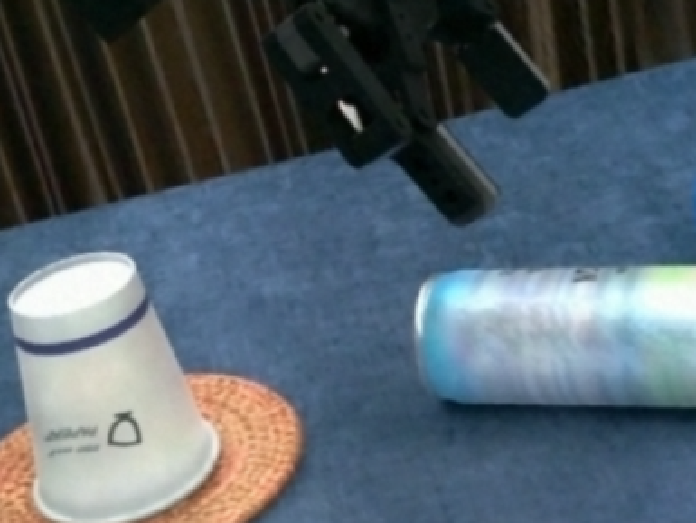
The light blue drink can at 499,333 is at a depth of 70.4 cm.
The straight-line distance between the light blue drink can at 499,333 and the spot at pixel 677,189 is 22.1 cm.
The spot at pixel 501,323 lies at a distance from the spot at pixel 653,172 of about 23.8 cm.
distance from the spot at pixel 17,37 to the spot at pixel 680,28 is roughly 48.9 cm
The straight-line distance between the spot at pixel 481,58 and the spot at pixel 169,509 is 22.7 cm.
